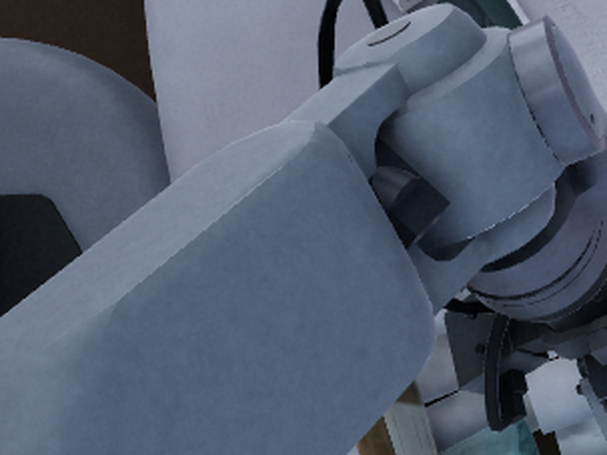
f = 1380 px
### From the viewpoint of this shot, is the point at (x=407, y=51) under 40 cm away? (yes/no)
No.

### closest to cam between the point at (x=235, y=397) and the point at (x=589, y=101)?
point at (x=235, y=397)

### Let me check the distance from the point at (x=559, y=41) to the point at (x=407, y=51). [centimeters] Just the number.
6.0

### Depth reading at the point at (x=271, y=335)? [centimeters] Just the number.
43.4

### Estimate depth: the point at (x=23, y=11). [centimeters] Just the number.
169.9

